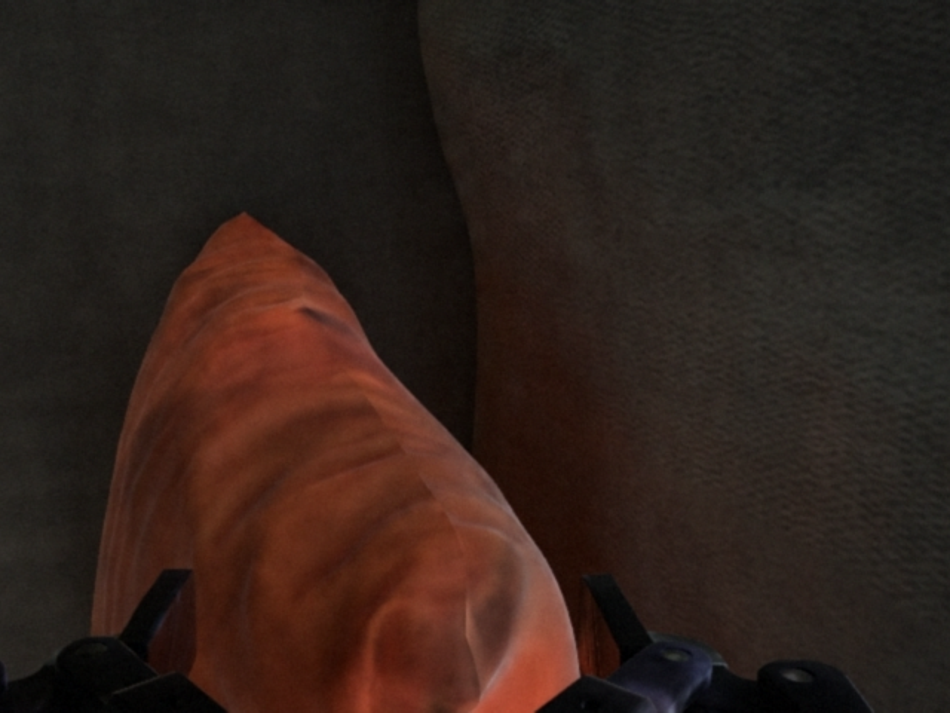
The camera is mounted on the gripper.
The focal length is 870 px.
<question>In the gripper's own coordinates, how far up or down is point 898,354 from its approach axis?
Options: down: 2.2 inches | up: 2.2 inches</question>
<answer>up: 2.2 inches</answer>
<question>Point 536,528 is to the right of the end effector, true?
Options: Yes | No</question>
<answer>Yes</answer>
<question>Give the two-axis move, ignoring depth, that centers the gripper on point 275,639.
Options: right: 1.1 inches, then down: 0.7 inches | left: 1.1 inches, then down: 0.7 inches</question>
<answer>left: 1.1 inches, then down: 0.7 inches</answer>
